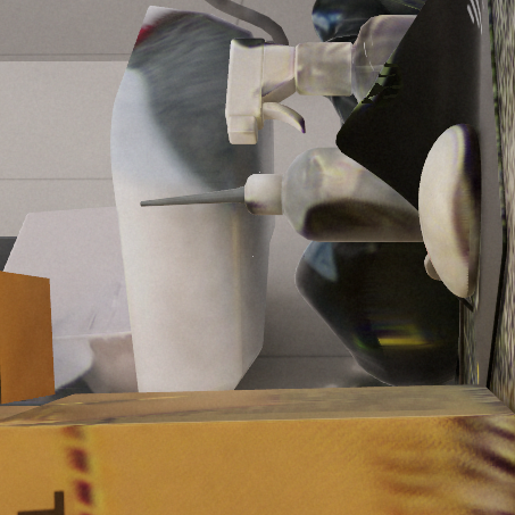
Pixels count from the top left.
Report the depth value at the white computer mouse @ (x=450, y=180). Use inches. 27 inches
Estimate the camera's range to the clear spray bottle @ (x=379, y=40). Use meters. 0.76 meters
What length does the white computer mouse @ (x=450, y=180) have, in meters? 0.09 meters
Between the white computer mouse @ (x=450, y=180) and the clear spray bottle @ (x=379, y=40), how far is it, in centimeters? 11 centimeters
